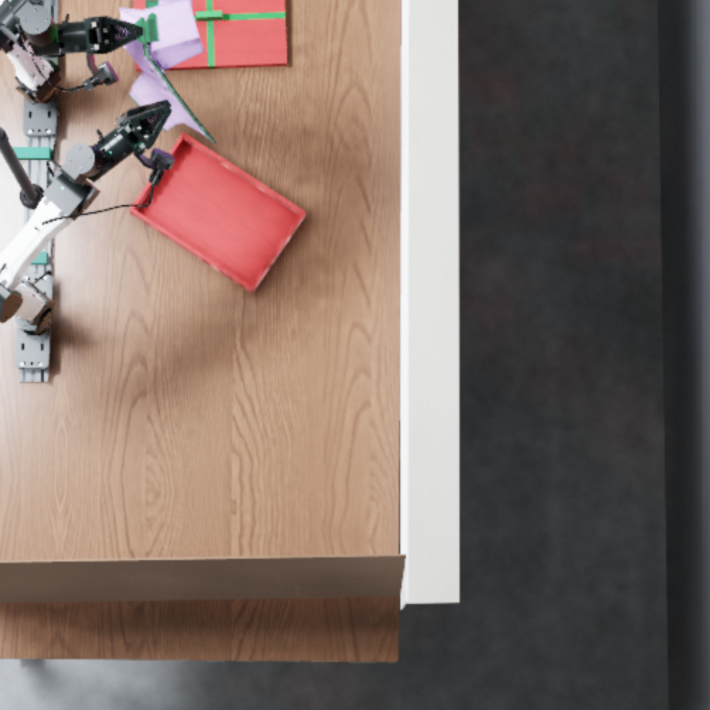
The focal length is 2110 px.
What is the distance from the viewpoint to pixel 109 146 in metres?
3.948

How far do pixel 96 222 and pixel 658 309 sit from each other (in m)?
1.502

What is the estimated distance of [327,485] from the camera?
14.401 ft

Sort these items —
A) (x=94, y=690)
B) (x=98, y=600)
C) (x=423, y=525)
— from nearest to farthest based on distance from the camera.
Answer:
1. (x=423, y=525)
2. (x=98, y=600)
3. (x=94, y=690)

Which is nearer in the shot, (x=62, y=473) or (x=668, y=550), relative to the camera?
(x=62, y=473)

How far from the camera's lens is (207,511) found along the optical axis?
437.8 centimetres

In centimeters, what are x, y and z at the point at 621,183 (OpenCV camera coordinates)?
(66.6, -42.9, 526.5)

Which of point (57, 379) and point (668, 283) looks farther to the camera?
point (668, 283)

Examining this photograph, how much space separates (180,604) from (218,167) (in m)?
0.931

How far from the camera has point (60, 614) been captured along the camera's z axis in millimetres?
4339

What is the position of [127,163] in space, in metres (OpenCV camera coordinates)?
(-0.485, -0.410, 4.500)

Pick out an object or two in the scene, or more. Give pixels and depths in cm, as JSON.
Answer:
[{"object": "purple cloth", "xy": [180, 33], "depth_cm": 388.0}, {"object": "box", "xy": [234, 232], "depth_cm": 447.3}]

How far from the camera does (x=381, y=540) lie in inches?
172.10

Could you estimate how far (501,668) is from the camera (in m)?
5.062

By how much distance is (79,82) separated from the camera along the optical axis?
4529 mm

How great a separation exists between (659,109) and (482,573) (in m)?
1.246

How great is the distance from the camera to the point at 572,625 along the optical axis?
5.080 m

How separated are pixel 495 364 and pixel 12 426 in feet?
4.353
